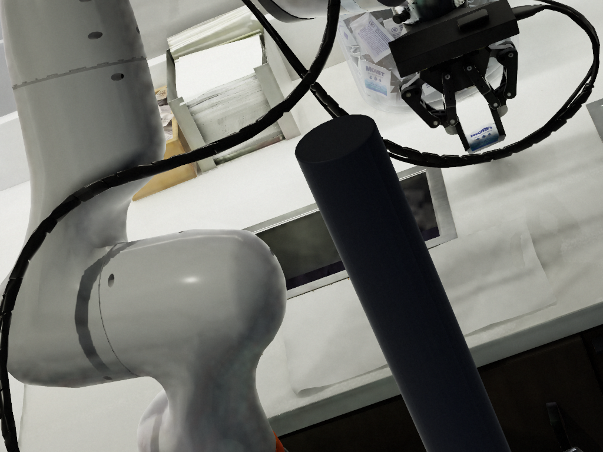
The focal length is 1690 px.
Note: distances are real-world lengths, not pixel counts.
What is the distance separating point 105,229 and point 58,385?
0.13 meters

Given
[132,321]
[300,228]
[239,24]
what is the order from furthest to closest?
[239,24]
[300,228]
[132,321]

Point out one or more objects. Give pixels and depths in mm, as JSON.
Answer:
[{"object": "white rectangular sheet", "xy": [477, 278], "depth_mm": 1739}, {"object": "napkin", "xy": [227, 65], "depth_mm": 2167}]

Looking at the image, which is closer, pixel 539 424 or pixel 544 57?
pixel 539 424

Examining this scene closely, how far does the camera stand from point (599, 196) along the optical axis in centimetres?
178.4

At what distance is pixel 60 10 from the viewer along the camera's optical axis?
129.3 cm

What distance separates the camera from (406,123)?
2085 millimetres

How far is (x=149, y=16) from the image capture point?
227.2 centimetres

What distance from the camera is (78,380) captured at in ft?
4.44

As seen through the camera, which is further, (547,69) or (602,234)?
(547,69)

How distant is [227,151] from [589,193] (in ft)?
1.83

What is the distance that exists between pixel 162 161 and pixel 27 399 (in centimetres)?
64.8

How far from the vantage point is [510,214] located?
1.82m

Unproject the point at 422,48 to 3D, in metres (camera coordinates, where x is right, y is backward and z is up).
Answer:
(0.126, -1.755, 0.185)

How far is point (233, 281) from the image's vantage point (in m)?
1.28

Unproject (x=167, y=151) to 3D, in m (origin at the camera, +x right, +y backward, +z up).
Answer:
(-0.171, -2.158, 0.095)

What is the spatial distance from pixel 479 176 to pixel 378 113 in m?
0.26

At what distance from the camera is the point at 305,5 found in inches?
68.48
